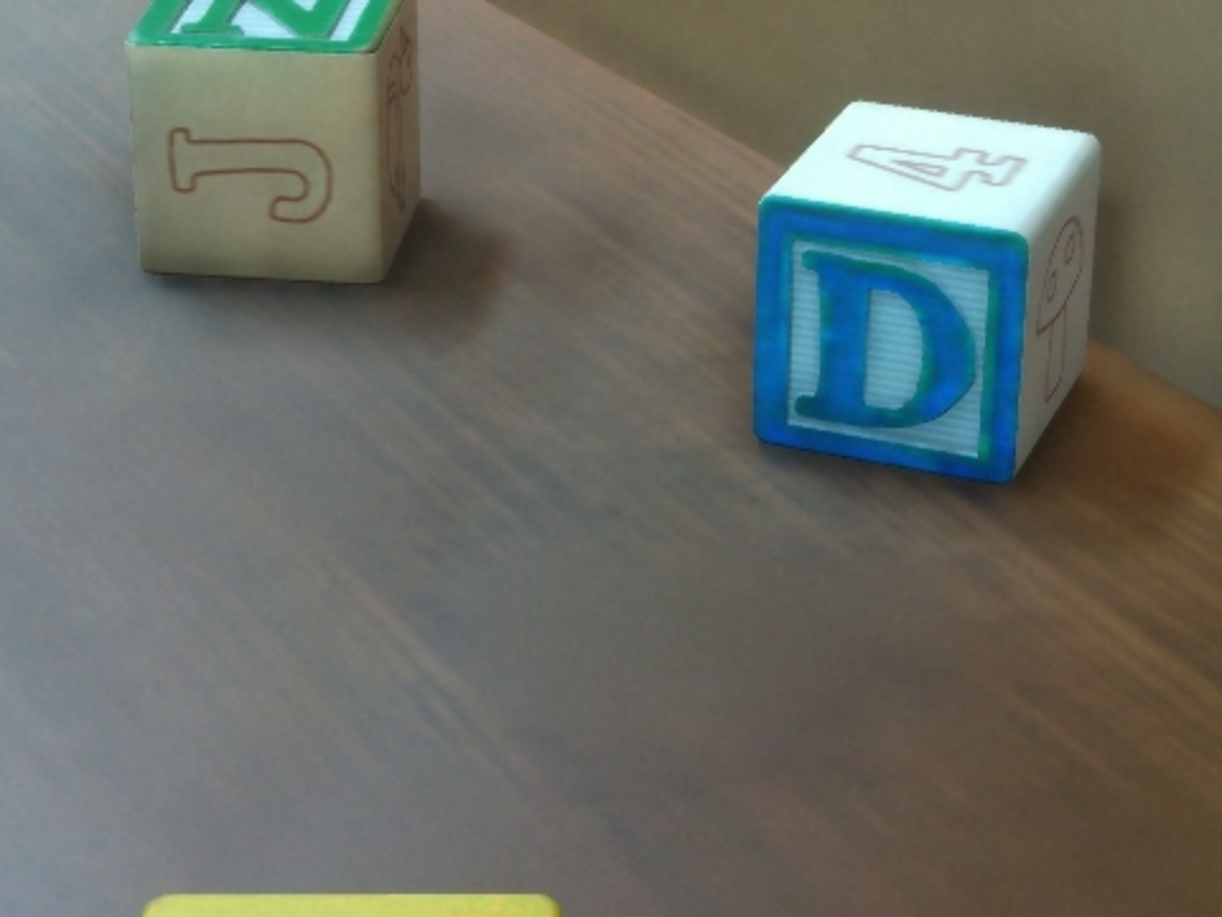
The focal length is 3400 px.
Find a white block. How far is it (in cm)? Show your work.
Pixel: (925, 327)
Endpoints: (896, 465), (946, 112)
Span in pixels = √((946 − 896)² + (465 − 112)²) = 357 px
Physical span ≈ 4.1 cm
Distance = focal length × physical span / span in pixels = 3400 × 4.1 / 357 = 39.0 cm
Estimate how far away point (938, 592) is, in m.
0.34
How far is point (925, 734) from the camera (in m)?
0.32
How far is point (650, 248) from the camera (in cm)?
42.2
